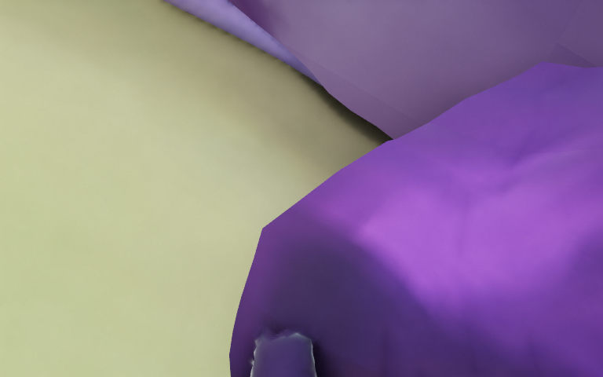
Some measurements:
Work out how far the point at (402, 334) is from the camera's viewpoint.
3.4 inches
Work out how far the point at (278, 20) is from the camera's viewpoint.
6.1 inches
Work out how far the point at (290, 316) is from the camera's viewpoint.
3.6 inches
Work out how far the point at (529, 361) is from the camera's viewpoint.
3.0 inches
